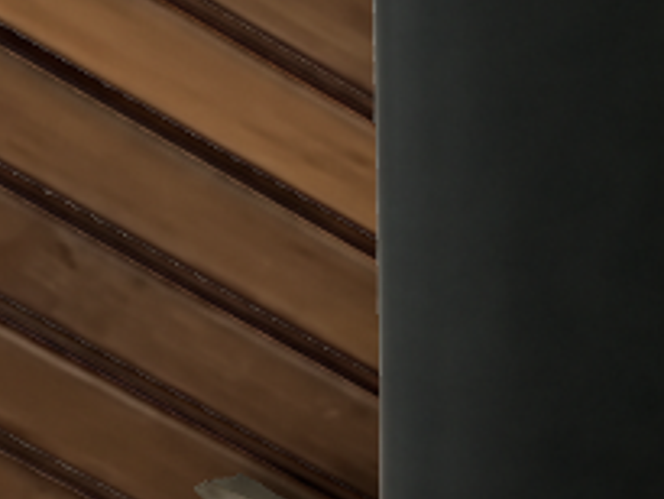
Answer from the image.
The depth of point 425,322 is 90 millimeters.
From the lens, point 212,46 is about 153 millimeters away.
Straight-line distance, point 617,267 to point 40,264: 85 millimeters.
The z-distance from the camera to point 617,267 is 87 millimeters.
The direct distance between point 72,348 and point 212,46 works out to 34 millimeters.
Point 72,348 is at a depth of 162 millimeters.
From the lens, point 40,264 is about 160 millimeters away.
